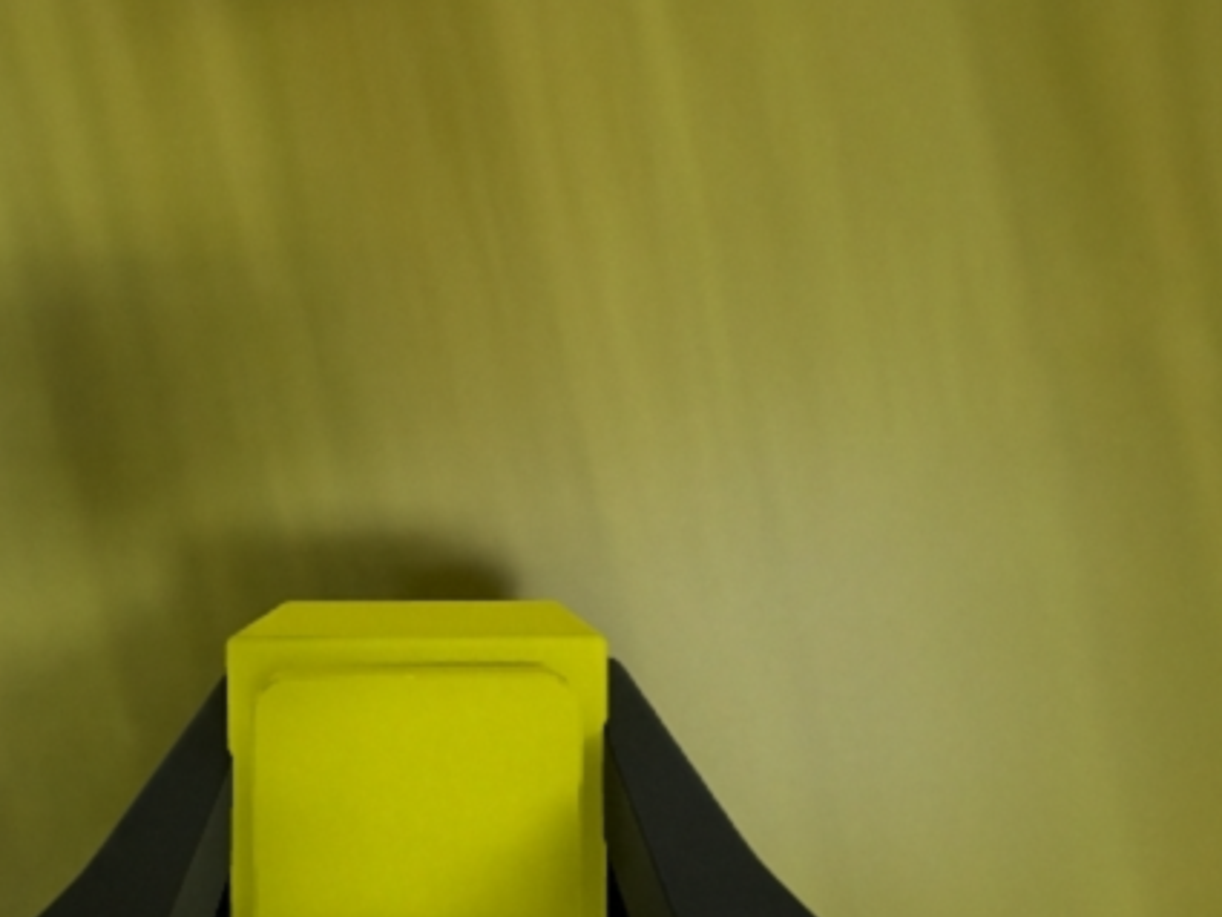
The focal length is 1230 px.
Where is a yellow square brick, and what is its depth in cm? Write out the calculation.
Location: (363, 780)
Endpoints: (232, 803), (603, 803)
Apparent span = 603 − 232 = 371 px
Physical span ≈ 3.1 cm
Distance from the camera = focal length × physical span ÷ apparent span = 1230 × 3.1 ÷ 371 = 10.3 cm
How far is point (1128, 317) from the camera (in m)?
0.15
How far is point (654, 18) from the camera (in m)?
0.15
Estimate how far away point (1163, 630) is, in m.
0.16
